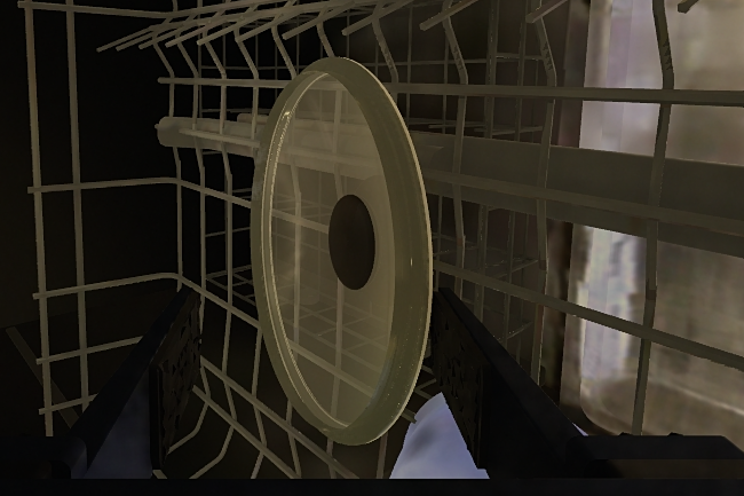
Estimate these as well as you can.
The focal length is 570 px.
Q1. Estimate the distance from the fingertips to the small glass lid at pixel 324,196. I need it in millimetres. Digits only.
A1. 98

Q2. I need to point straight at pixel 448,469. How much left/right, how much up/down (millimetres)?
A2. right 47, down 59

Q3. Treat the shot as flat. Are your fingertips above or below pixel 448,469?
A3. above

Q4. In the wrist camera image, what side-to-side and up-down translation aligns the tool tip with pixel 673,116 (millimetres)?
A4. right 304, up 56

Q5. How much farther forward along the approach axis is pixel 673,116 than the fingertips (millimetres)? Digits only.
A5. 307

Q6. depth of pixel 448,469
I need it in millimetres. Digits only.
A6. 203

